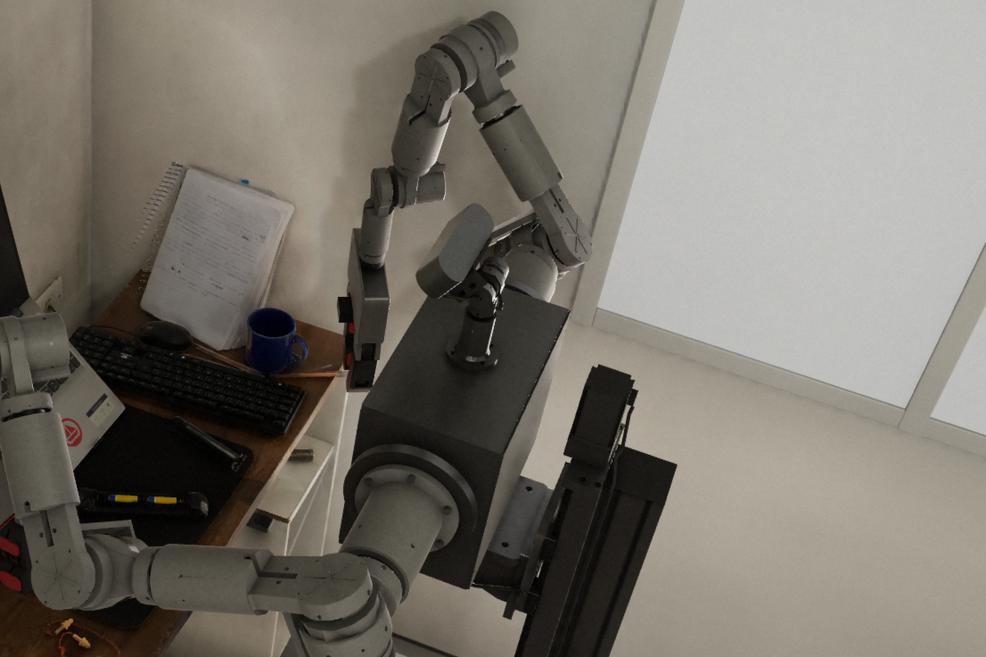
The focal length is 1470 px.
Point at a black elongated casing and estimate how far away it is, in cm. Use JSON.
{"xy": [191, 435], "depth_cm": 245.2}
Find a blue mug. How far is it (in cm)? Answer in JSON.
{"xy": [265, 347], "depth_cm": 257.8}
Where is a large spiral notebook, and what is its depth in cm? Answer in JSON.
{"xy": [233, 244], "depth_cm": 263.0}
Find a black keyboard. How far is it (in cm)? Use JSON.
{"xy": [215, 390], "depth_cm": 254.1}
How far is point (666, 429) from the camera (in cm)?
261.8
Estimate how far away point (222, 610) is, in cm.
161.0
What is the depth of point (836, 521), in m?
2.609
